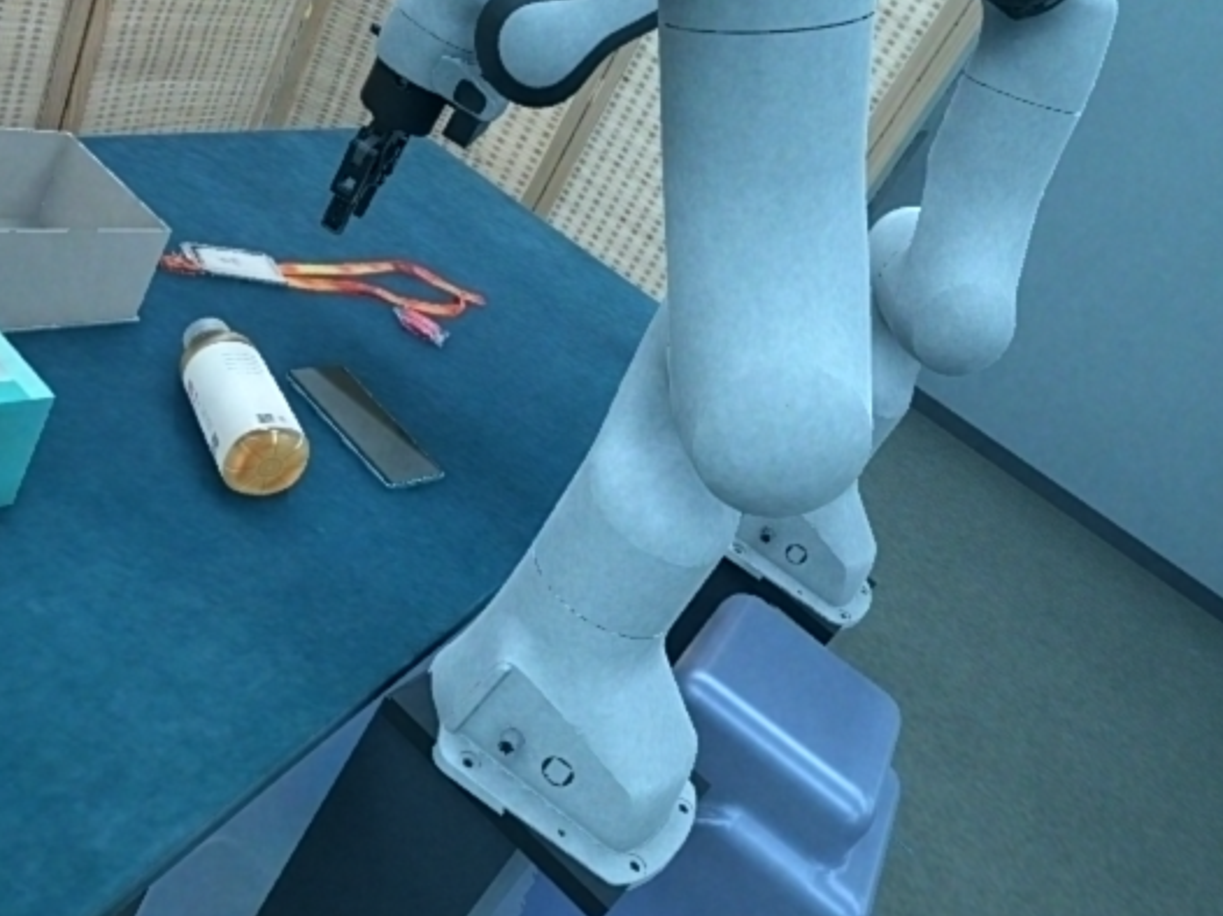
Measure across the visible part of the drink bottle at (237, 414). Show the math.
Actual span ~ 6.7 cm
Opposite edges: (203, 432), (281, 393)
Span in pixels = sqrt((281 - 203)**2 + (432 - 393)**2) = 87 px
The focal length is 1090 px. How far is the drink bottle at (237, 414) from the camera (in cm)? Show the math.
Distance = focal length * actual span / span in pixels = 1090 * 6.7 / 87 = 83.9 cm
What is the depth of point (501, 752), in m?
0.730
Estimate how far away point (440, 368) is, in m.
1.197
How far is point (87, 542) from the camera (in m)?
0.751
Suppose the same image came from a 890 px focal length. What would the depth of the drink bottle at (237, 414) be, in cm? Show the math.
Distance = focal length * actual span / span in pixels = 890 * 6.7 / 87 = 68.5 cm
